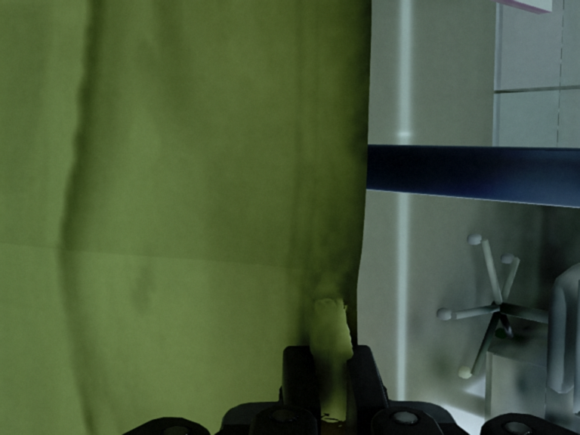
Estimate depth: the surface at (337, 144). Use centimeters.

15

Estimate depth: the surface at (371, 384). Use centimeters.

12

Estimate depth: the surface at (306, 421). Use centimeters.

10

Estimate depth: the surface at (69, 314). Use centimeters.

22

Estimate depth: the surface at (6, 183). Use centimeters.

23

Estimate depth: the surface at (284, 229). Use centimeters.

15

